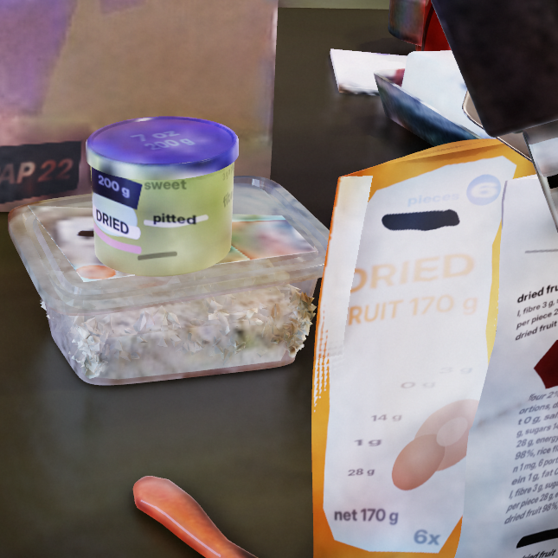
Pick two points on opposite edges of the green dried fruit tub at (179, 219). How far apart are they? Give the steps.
Real span ≈ 7.7 cm
Endpoints: (93, 222), (231, 218)
Apparent span = sqrt((231 - 93)^2 + (222 - 218)^2) = 138 px
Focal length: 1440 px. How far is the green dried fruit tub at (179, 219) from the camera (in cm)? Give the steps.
Depth = focal length * real span / apparent span = 1440 * 7.7 / 138 = 80.3 cm
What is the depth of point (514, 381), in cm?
53.8
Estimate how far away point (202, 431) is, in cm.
75.0
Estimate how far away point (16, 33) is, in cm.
97.9
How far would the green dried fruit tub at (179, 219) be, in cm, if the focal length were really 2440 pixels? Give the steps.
Depth = focal length * real span / apparent span = 2440 * 7.7 / 138 = 136.1 cm
